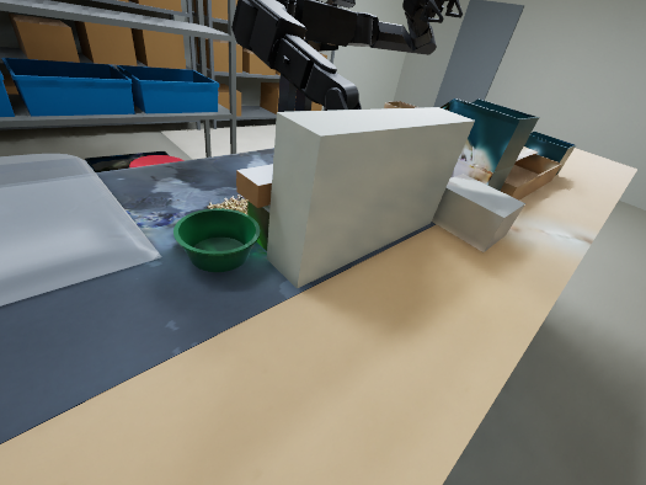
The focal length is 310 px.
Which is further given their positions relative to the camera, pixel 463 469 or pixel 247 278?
pixel 463 469

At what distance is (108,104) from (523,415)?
9.003 ft

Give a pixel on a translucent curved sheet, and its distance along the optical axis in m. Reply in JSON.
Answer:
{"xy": [78, 219], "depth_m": 0.441}

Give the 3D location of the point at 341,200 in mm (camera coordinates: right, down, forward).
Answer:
(24, -55, 399)

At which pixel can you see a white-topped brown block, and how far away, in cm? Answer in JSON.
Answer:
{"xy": [256, 193], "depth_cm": 41.0}

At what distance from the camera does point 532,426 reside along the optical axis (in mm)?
1377

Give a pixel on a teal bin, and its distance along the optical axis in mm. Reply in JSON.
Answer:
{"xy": [540, 143], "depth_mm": 1090}

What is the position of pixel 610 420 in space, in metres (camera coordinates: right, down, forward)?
(1.431, 0.882, 1.456)

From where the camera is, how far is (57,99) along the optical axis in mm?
1686

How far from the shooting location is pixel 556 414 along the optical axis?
1.44m

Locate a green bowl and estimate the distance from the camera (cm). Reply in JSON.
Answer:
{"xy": [197, 234], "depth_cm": 48.4}

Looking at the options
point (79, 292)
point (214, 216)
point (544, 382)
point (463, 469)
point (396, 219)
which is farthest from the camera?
point (544, 382)

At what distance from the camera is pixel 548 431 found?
1368mm

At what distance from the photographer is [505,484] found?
3.844ft

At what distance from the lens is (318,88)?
0.66 meters

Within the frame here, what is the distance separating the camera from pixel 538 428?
4.498 feet

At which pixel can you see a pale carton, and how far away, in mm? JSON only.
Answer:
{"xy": [481, 208], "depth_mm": 583}

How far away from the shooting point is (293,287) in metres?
0.45

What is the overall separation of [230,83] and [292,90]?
108.1 centimetres

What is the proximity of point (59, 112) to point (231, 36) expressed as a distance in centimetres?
107.1

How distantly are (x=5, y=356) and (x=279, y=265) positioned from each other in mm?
294

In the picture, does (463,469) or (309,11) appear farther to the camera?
(463,469)
